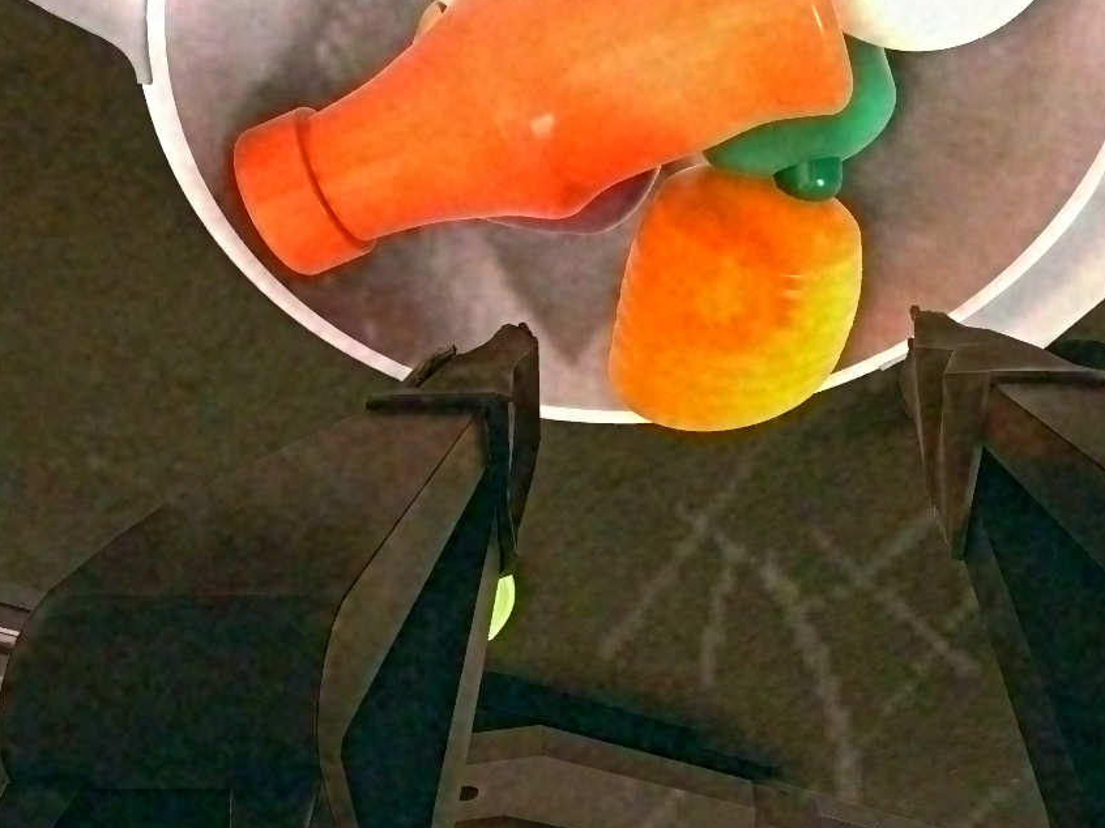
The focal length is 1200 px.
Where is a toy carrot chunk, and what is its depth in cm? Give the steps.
Position in the image: (746, 342)
Edge pixels: (706, 430), (768, 177)
Size in pixels = √((768 - 706)² + (430 - 177)²) = 260 px
Actual size ≈ 3.8 cm
Distance from the camera = focal length · actual size / size in pixels = 1200 · 3.8 / 260 = 17.5 cm
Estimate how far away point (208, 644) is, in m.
0.07
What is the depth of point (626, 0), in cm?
13.7
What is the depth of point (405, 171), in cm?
14.7
